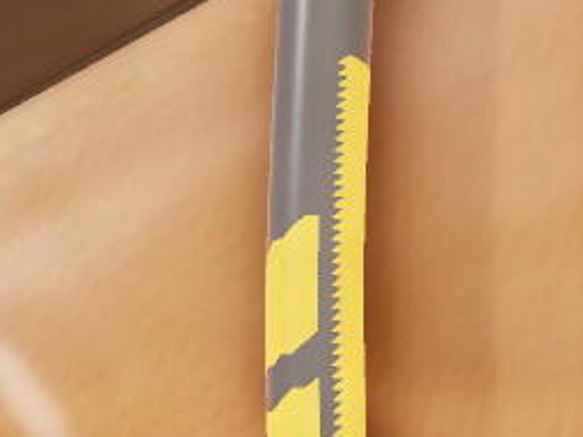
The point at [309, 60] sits 150 millimetres from the camera.
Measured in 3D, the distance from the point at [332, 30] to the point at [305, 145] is 15 millimetres.
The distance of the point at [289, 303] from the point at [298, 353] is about 6 millimetres.
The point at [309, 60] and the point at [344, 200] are 18 millimetres apart.
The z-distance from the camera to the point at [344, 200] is 148 millimetres.
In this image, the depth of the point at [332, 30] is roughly 151 millimetres.
